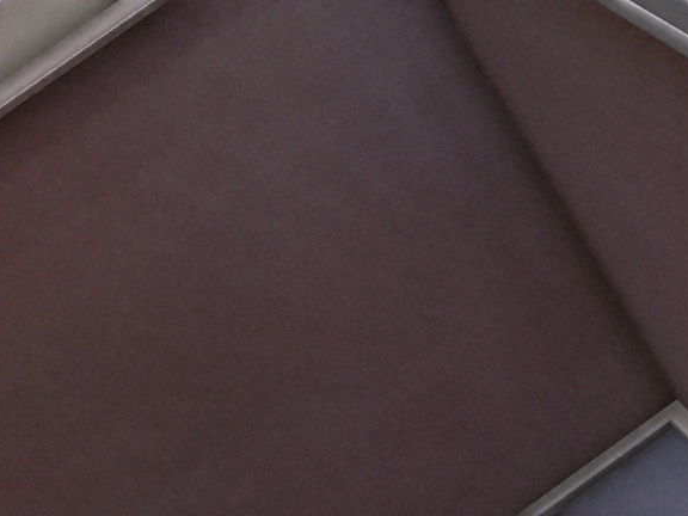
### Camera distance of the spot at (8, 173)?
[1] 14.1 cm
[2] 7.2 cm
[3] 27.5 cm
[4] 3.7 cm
3

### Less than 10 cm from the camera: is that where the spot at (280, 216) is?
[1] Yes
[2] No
2

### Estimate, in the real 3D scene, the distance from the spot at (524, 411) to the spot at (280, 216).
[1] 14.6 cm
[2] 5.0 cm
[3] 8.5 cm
2

